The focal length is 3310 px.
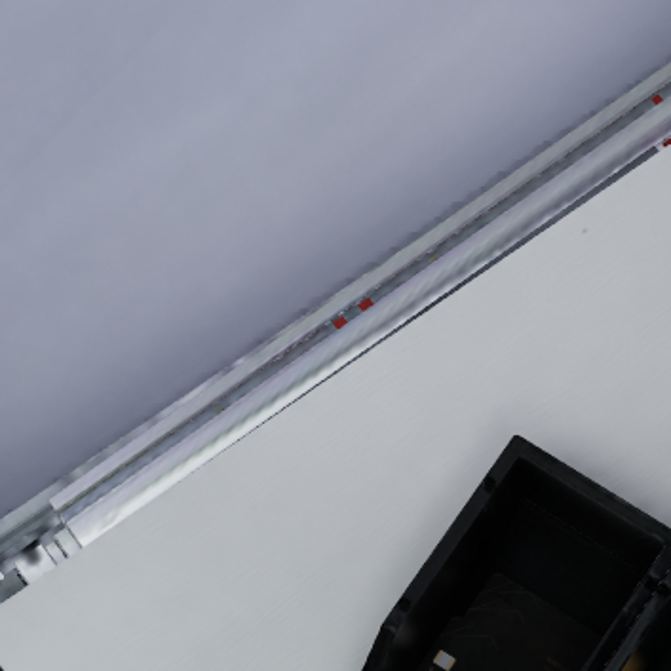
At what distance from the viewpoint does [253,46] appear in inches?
70.39

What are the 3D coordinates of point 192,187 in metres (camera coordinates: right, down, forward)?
(-0.081, -0.084, 1.885)

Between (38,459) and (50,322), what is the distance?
178 millimetres

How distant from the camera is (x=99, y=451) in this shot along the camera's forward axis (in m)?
2.122

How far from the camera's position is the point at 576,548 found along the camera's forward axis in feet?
6.587

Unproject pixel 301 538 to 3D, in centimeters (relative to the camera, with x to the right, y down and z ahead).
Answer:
(-2.1, 12.4, 202.3)

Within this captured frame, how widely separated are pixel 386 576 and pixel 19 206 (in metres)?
0.380

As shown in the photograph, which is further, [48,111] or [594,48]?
[594,48]

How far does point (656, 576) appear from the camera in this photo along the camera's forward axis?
191.8 centimetres

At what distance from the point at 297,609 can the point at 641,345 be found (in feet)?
0.891

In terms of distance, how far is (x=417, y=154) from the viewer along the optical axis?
2.048 metres

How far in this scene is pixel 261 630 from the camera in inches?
78.86

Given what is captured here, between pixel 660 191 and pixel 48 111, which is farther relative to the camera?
pixel 660 191

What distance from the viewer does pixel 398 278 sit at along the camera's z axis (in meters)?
2.121

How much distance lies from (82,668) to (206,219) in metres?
0.288

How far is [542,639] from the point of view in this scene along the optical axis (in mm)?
1985
